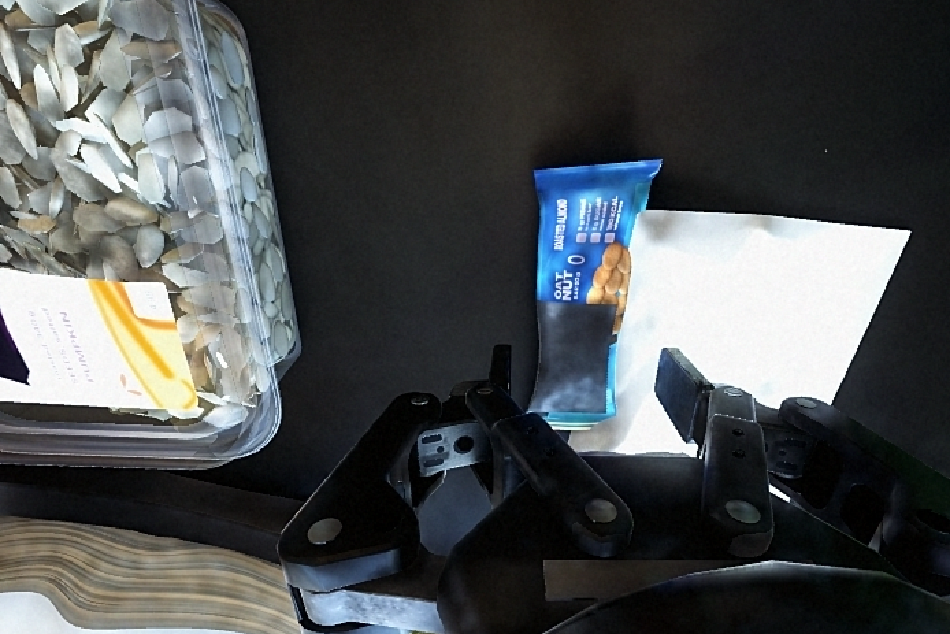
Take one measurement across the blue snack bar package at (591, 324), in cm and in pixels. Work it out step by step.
Actual span ≈ 13.3 cm
Endpoints: (588, 428), (597, 164)
Span in the image = √((597 − 588)² + (428 − 164)²) = 264 px
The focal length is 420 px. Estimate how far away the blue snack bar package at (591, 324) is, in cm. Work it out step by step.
Depth = focal length × actual span ÷ span in the image = 420 × 13.3 ÷ 264 = 21.2 cm
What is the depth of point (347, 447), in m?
0.25
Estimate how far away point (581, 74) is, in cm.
17.2
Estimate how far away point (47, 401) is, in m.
0.16
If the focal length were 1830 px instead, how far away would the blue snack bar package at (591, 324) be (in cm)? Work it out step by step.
Depth = focal length × actual span ÷ span in the image = 1830 × 13.3 ÷ 264 = 92.2 cm
